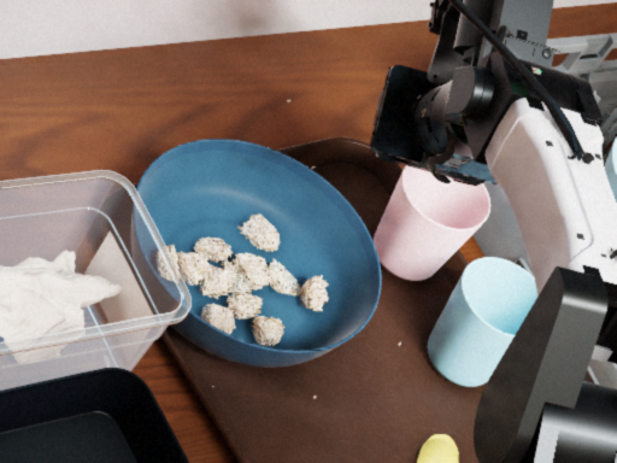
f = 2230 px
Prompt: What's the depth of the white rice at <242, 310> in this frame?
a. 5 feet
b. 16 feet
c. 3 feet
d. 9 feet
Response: a

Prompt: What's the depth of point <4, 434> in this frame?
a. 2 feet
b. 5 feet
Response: b

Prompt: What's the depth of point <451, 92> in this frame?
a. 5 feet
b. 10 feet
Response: a

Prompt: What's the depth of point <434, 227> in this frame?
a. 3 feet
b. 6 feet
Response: b

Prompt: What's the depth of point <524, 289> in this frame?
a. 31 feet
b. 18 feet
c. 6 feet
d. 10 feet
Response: c

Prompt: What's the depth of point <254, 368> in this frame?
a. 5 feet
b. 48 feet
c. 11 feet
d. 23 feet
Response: a

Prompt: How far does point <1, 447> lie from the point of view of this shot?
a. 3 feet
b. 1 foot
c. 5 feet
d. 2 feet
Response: c

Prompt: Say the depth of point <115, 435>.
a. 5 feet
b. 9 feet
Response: a

